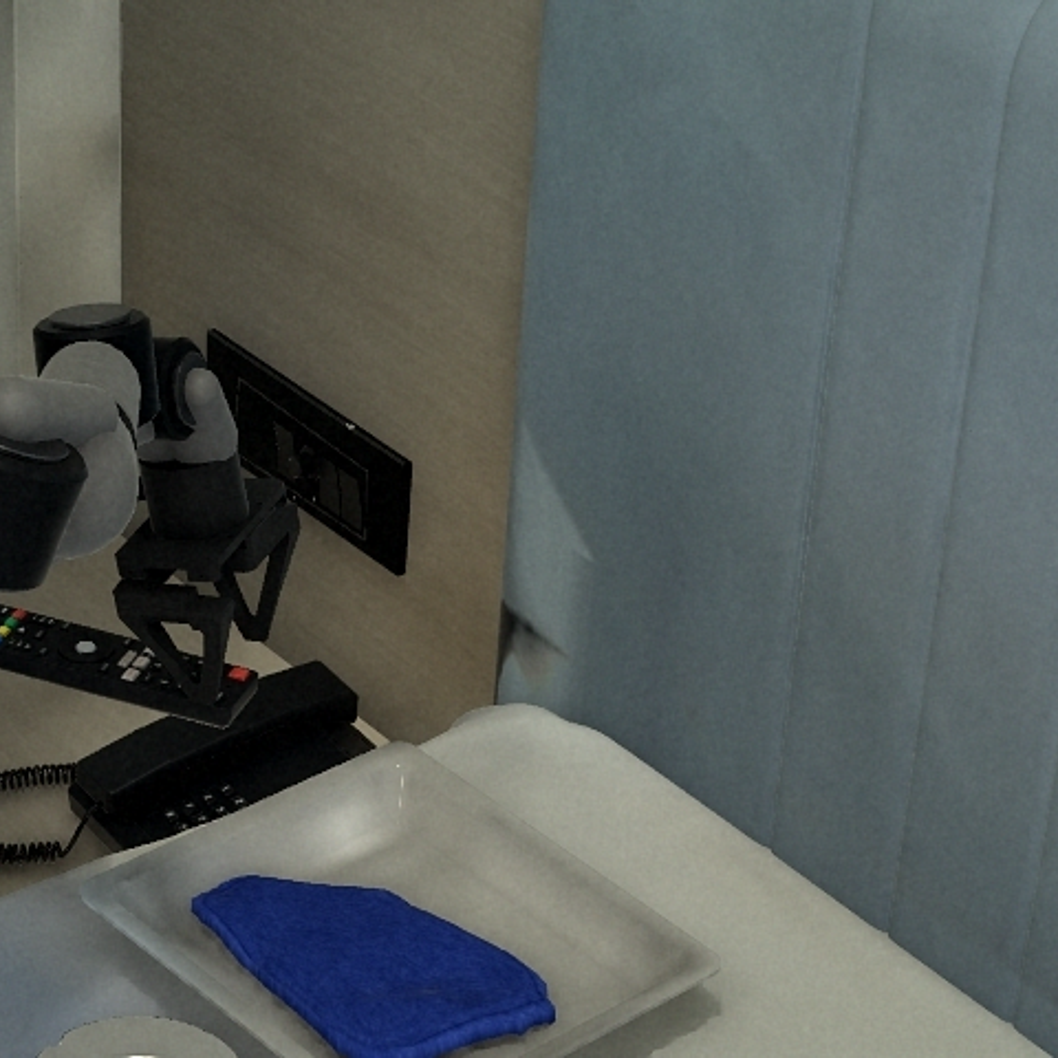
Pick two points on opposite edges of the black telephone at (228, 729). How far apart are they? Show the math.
Real span ≈ 19.6 cm
Endpoints: (79, 786), (345, 685)
Span in pixels = √((345 - 79)² + (786 - 685)²) = 285 px
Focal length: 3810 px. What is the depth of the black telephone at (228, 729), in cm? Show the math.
Depth = focal length · real span / span in pixels = 3810 · 19.6 / 285 = 262.0 cm
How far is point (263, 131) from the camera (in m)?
2.560
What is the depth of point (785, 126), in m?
2.052
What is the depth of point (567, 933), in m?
2.150
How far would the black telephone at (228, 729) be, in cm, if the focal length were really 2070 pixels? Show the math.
Depth = focal length · real span / span in pixels = 2070 · 19.6 / 285 = 142.4 cm
